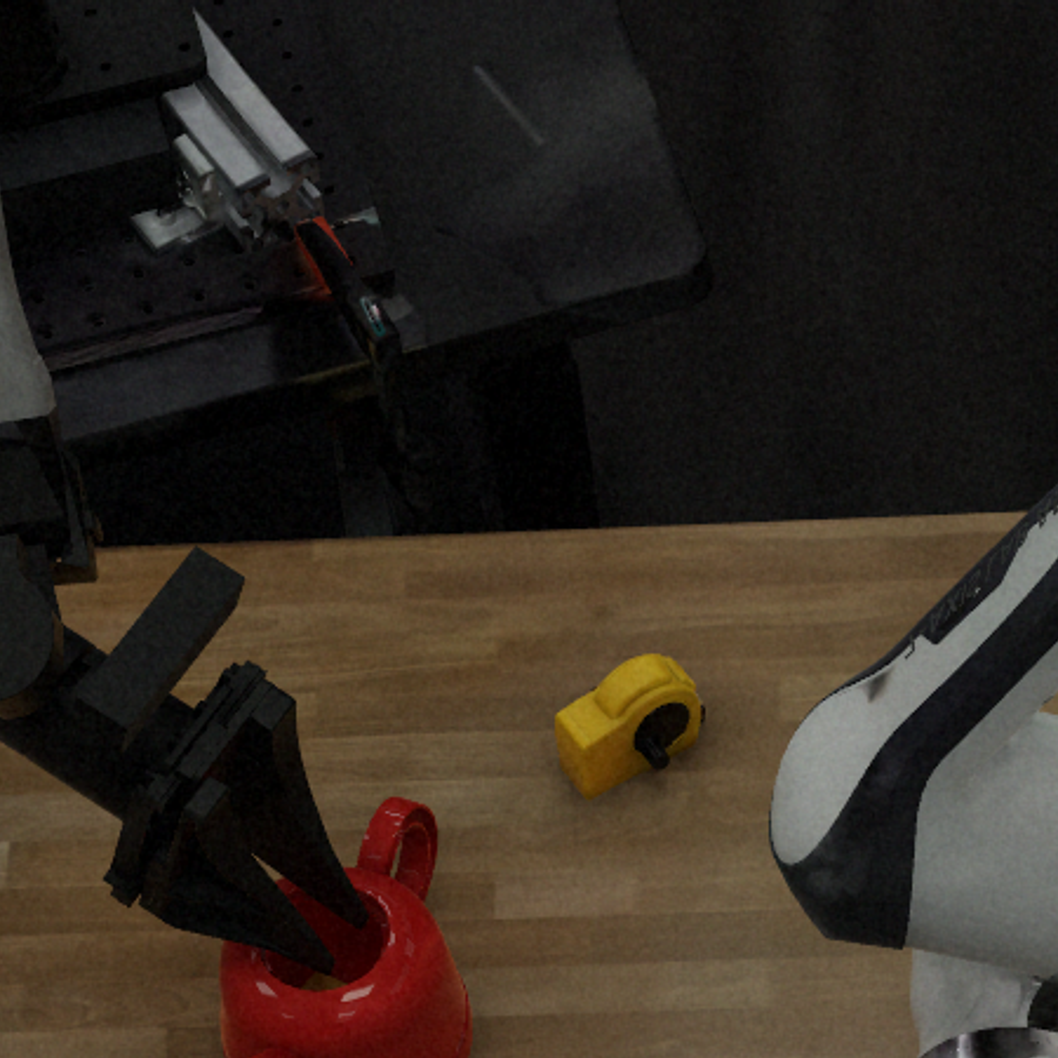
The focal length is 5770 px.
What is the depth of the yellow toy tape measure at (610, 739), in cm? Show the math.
Real span ≈ 7.2 cm
Edge pixels: (566, 774), (689, 679)
Apparent span = √((689 − 566)² + (774 − 679)²) = 155 px
Depth = focal length × real span / apparent span = 5770 × 7.2 / 155 = 268.0 cm
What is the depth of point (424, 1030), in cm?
249.3
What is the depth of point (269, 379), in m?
2.82
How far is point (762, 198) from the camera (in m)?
3.85
